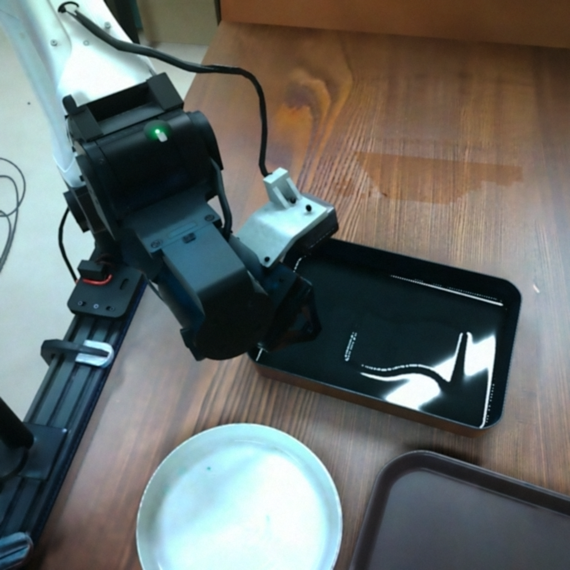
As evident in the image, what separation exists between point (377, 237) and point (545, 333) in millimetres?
228

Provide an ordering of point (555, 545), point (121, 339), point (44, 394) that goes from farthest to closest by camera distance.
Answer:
point (121, 339), point (44, 394), point (555, 545)

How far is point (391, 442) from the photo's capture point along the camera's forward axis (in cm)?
63.5

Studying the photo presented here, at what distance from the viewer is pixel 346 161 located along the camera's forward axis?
2.877ft

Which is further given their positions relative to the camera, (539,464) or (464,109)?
(464,109)

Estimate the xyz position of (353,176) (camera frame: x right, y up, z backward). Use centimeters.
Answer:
(9.4, 14.9, -86.0)

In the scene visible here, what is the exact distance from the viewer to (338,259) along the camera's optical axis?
757 mm

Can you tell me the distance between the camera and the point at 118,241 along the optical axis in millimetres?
701

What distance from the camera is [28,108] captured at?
2.17m

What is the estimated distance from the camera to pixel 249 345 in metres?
0.42

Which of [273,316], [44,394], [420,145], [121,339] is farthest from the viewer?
[420,145]

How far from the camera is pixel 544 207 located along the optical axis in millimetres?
810

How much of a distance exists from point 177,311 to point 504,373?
1.251ft

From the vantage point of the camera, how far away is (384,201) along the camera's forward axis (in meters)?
0.83

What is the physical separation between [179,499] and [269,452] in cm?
9.7

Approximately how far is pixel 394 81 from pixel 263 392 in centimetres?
56.1

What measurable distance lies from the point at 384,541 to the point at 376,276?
29.7cm

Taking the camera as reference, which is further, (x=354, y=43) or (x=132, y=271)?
(x=354, y=43)

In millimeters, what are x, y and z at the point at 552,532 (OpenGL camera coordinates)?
(245, -227, -574)

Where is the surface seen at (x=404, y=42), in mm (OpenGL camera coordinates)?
(197, 401, -1036)

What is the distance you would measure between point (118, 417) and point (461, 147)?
0.58 m

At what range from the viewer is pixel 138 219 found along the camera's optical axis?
0.41 m

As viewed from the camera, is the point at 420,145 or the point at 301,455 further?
the point at 420,145
